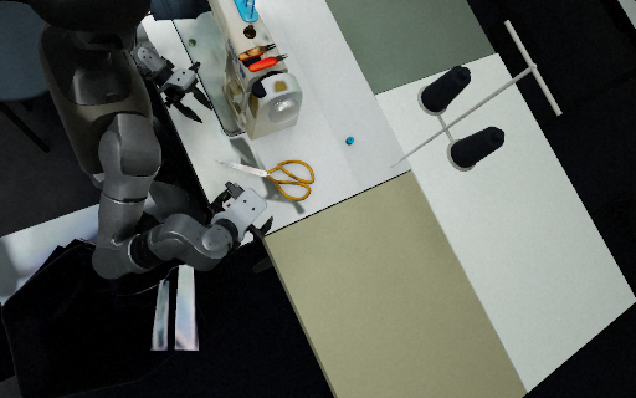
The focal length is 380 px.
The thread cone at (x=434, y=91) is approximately 5 cm in width.
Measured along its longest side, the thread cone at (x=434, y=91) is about 12 cm.
